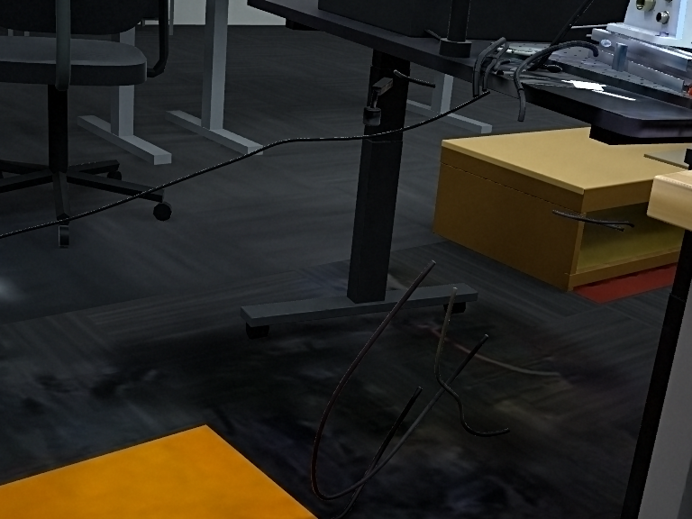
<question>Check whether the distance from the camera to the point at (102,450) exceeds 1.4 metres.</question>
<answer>Yes</answer>
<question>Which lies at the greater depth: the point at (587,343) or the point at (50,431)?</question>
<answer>The point at (587,343)</answer>
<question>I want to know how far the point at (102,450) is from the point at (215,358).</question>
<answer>0.43 metres</answer>
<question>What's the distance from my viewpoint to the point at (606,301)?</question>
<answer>2.65 metres</answer>
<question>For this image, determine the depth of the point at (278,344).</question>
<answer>2.21 metres</answer>
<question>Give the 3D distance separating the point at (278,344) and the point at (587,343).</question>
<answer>0.76 metres</answer>
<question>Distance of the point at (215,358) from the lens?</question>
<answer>2.12 metres</answer>
